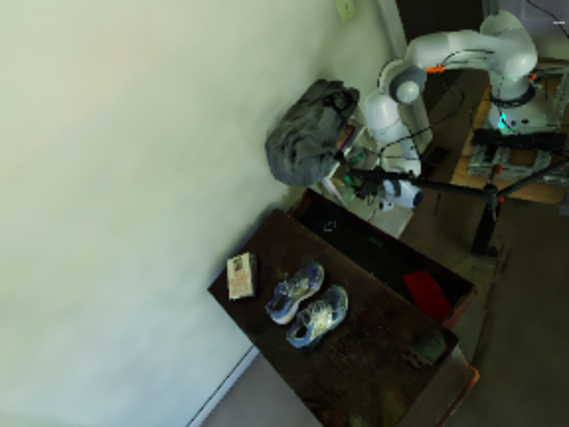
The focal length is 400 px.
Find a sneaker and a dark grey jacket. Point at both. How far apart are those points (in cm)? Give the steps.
Sneaker: at (289, 301), depth ≈ 143.6 cm
Dark grey jacket: at (323, 111), depth ≈ 157.0 cm
Difference in the image plane ≈ 73.1 cm
Depth difference = 157.0 - 143.6 = 13.4 cm
Straight-line distance = sqrt(difference in the image plane^2 + depth difference^2) = sqrt(73.1^2 + 13.4^2) = 74.3 cm
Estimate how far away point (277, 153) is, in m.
1.620
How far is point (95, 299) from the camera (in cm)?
152.0
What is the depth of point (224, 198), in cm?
168.9
